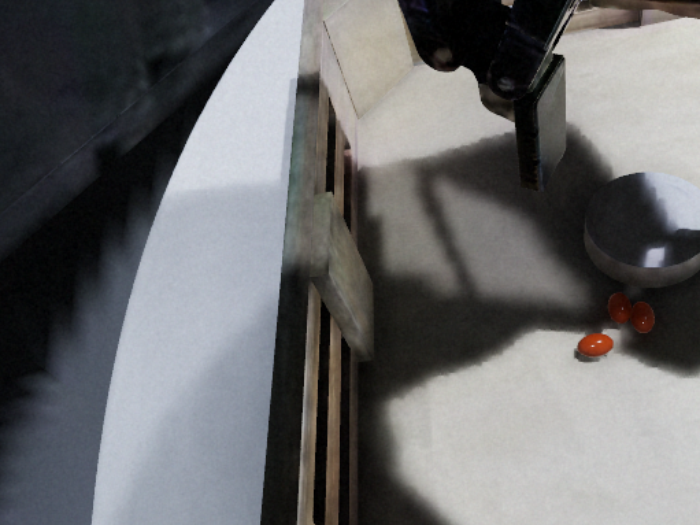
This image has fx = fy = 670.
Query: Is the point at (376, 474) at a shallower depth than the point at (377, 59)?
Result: Yes.
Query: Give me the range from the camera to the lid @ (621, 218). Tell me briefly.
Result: The lid @ (621, 218) sits about 8.3 in away.
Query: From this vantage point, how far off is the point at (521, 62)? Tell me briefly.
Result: About 6.6 in.
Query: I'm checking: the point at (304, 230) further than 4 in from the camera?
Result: Yes.
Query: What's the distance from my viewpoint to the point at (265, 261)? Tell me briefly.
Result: The depth is 10.3 in.
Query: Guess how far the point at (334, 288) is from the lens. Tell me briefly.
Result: Its depth is about 7.3 in.
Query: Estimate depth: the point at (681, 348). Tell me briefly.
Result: 7.6 in from the camera.
